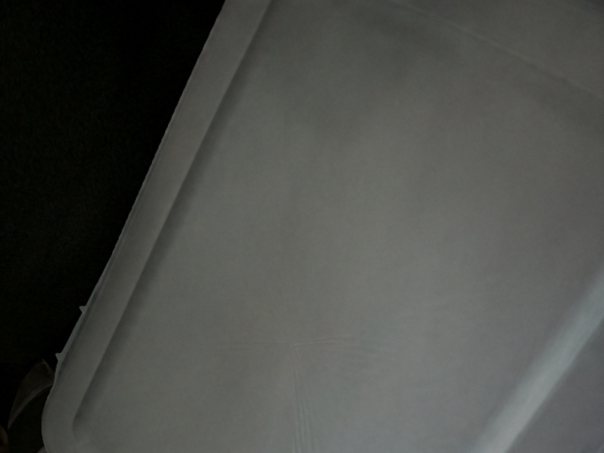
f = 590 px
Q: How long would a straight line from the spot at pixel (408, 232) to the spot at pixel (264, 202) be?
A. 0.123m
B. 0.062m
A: A
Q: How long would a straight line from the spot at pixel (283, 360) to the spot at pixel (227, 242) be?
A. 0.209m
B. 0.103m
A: B
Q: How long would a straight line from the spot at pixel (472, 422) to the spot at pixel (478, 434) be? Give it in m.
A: 0.007m
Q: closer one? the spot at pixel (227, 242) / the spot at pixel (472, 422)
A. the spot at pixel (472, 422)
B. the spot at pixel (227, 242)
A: A
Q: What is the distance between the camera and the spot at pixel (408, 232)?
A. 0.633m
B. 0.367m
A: B
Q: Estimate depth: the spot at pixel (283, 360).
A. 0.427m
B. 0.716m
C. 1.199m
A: A
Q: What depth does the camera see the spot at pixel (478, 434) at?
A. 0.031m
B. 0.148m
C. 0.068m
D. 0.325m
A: D
